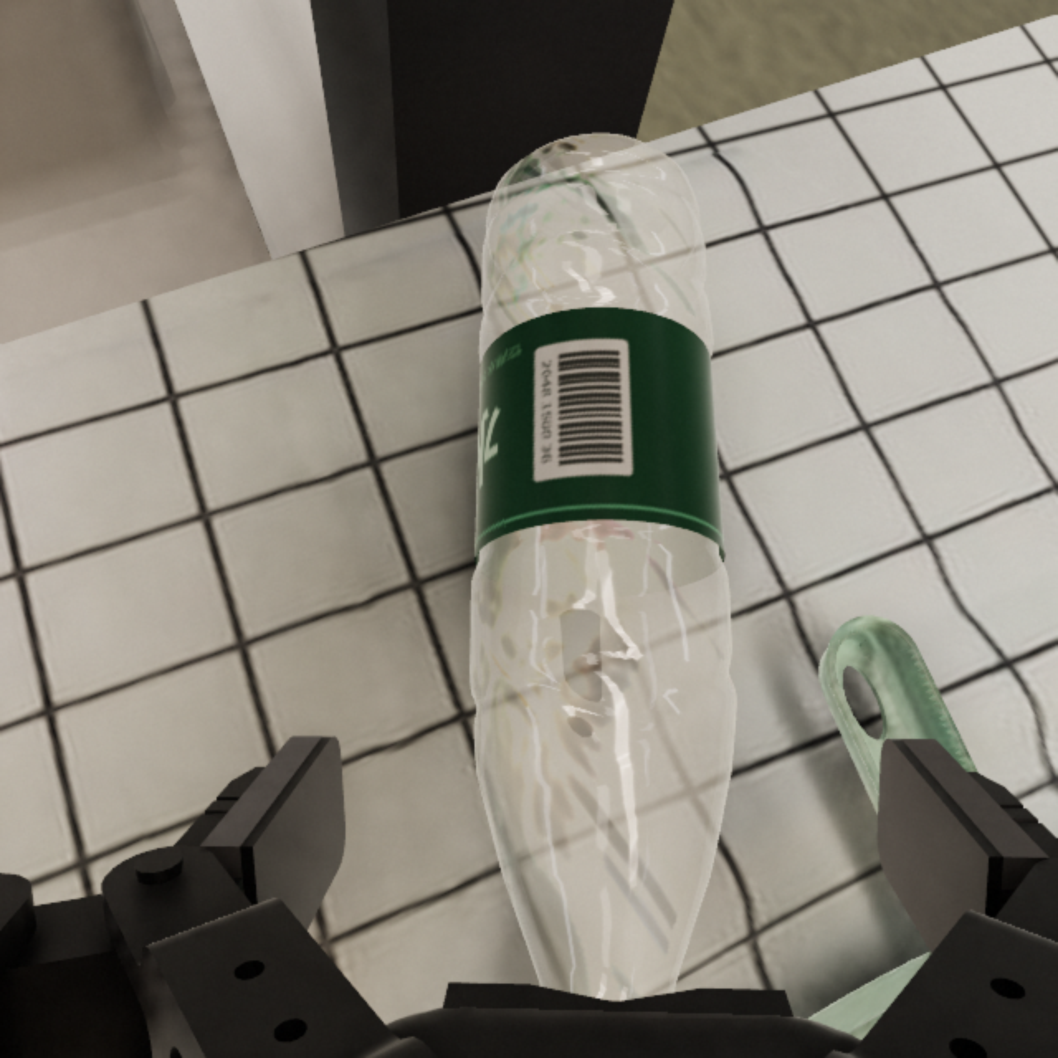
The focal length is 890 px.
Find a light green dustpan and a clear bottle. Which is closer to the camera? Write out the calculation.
Light green dustpan: pixel (895, 681), depth ≈ 22.0 cm
Clear bottle: pixel (630, 721), depth ≈ 17.6 cm
Compare the depths: 17.6 < 22.0
Closer: clear bottle
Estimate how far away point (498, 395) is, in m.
0.21
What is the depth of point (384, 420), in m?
0.26
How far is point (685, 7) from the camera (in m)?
1.34
